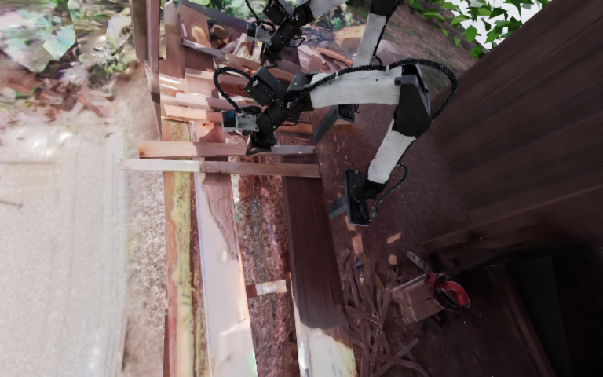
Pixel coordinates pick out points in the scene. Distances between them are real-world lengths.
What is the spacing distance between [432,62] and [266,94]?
34.0 centimetres

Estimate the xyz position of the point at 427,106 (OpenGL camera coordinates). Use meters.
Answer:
(0.251, 0.164, -0.452)

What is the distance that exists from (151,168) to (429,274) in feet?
5.26

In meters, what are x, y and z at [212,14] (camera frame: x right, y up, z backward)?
(-0.378, 0.738, -0.961)

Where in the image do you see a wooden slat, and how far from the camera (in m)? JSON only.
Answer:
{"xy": [187, 116], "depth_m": 0.703}

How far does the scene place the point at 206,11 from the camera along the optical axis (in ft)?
3.13

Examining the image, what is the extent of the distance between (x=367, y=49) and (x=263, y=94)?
483 mm

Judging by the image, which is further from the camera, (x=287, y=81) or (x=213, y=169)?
(x=287, y=81)

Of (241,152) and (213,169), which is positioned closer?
(213,169)

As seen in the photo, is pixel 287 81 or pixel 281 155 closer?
pixel 281 155

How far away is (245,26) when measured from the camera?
3.312 ft

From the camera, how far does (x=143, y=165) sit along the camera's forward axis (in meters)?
0.59

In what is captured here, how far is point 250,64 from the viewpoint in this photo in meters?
0.92

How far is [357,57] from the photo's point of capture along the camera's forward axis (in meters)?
0.81

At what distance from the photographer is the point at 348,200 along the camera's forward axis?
78.1cm

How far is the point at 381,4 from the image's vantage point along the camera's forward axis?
0.66 m

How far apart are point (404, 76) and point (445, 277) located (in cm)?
144.4

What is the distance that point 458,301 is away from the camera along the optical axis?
1.41m
